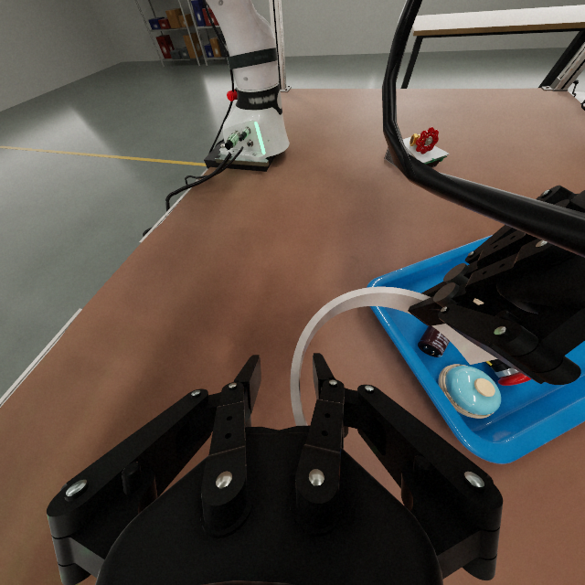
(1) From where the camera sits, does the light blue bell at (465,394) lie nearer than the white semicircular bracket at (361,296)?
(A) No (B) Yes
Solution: (A)
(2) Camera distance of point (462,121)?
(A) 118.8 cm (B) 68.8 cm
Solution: (B)
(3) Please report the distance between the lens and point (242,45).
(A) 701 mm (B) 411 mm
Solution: (B)
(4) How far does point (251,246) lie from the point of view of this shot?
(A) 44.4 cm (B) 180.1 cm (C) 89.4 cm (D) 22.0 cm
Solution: (A)
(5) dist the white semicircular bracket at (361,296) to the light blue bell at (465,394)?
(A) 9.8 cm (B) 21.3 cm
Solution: (B)
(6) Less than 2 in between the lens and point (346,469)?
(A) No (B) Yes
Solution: (A)
